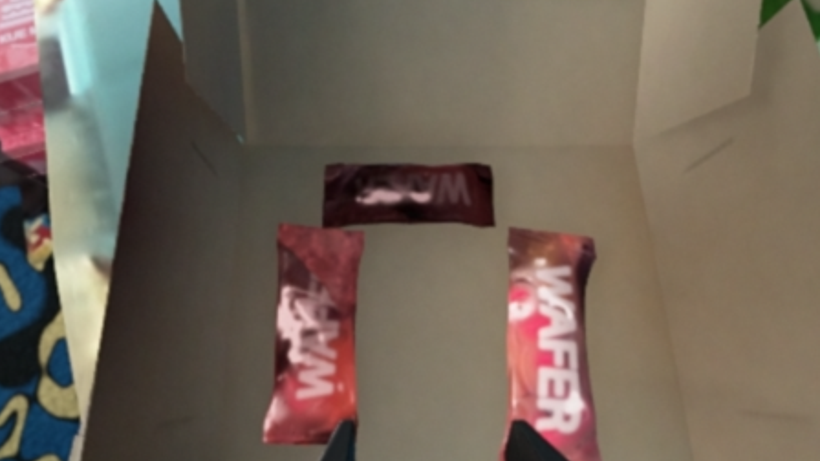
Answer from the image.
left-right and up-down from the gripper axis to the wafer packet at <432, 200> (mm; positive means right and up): (10, 28)
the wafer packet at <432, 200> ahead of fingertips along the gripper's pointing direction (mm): 99
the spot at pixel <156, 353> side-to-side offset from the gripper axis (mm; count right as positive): -78
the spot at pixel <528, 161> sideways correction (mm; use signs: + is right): 59
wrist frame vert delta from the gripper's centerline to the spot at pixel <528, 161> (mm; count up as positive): 38
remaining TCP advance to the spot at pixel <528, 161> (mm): 128
